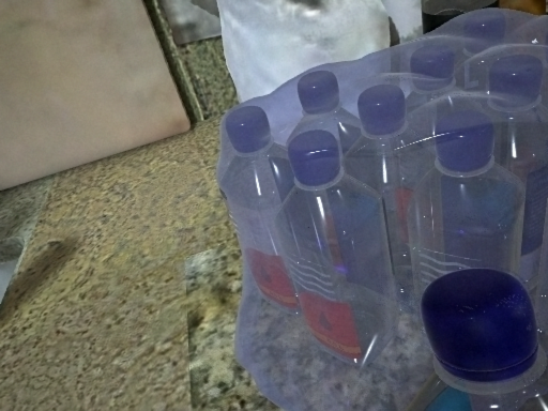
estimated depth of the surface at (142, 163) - 721 millimeters.
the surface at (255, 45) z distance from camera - 572 millimeters.
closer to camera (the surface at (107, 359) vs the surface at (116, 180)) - The surface at (107, 359).
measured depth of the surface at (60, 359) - 440 millimeters.
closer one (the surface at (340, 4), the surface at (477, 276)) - The surface at (477, 276).
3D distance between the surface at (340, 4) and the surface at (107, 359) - 446 millimeters.
